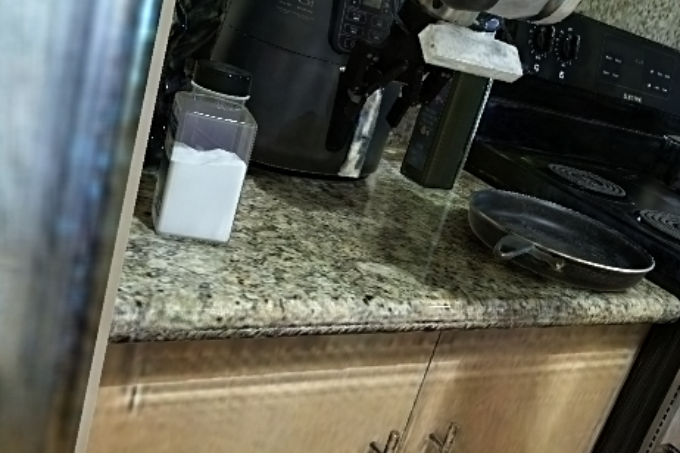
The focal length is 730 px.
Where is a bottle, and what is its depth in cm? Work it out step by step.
Pixel: (200, 136)
Endpoints: (187, 239), (220, 92)
Span in the image = sqrt((220 - 187)**2 + (239 - 92)**2) = 151 px
Actual span ~ 14.6 cm
Distance from the camera = focal length * actual span / span in the image = 730 * 14.6 / 151 = 70.6 cm
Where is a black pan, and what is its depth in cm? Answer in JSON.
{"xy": [574, 236], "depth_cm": 115.4}
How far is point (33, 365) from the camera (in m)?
0.383
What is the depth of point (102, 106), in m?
0.345
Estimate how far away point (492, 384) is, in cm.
93.4
